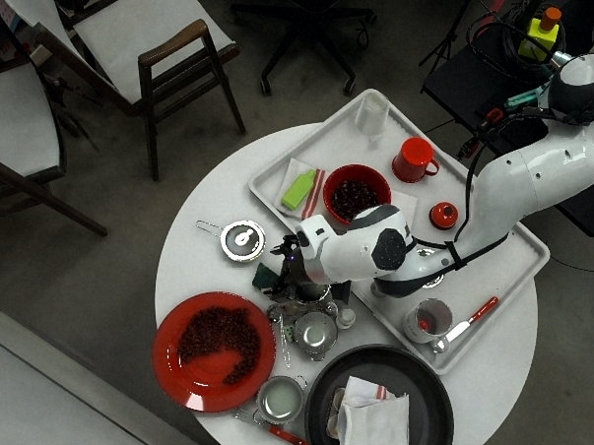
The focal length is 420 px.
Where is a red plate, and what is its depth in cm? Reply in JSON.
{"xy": [178, 381], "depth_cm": 88.2}
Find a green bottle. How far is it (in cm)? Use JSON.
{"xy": [294, 198], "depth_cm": 100.4}
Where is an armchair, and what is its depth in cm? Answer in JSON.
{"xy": [145, 54], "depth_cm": 127.5}
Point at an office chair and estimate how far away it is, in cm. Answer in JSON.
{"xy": [311, 21], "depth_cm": 194.0}
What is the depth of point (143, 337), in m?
1.61
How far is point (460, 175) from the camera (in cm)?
109.4
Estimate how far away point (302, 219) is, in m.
1.02
